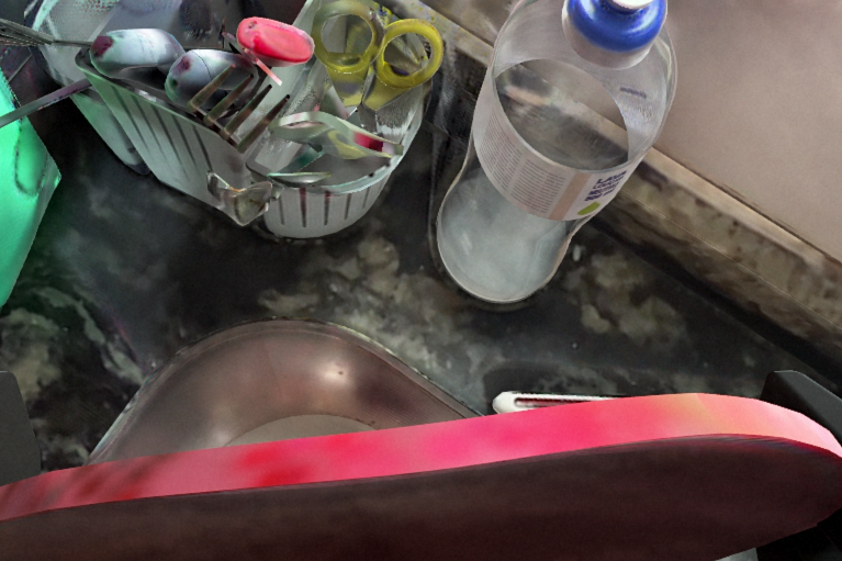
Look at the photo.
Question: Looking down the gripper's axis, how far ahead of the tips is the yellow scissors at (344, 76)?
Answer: I'd say 31.7 cm.

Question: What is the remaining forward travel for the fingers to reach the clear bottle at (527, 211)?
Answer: Approximately 23.2 cm.

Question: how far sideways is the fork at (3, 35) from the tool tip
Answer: About 12.7 cm left.

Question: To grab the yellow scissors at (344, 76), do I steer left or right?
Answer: That's left.

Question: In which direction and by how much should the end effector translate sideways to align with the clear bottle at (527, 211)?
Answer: Maybe 4.8 cm right.

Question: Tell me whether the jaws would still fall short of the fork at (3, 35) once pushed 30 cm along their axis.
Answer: no

